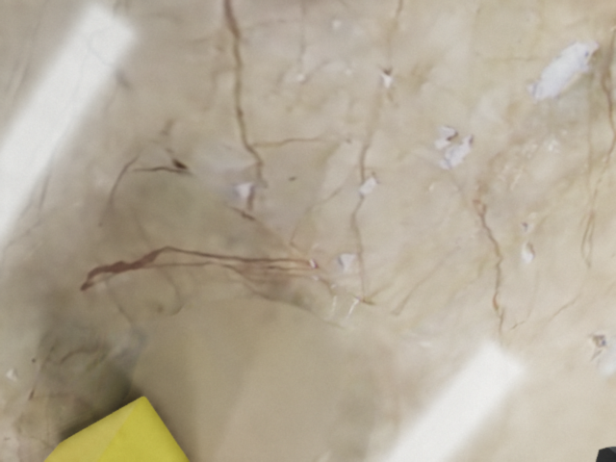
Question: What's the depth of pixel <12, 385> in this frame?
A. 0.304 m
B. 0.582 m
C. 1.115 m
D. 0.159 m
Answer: A.

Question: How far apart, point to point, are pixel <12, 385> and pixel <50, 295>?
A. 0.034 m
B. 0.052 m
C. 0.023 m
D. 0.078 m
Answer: B.

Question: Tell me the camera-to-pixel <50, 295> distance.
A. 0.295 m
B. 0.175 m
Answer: A.

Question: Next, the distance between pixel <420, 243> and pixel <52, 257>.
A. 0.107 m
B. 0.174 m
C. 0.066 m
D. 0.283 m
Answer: B.

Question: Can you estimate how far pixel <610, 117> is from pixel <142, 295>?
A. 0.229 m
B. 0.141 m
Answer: A.

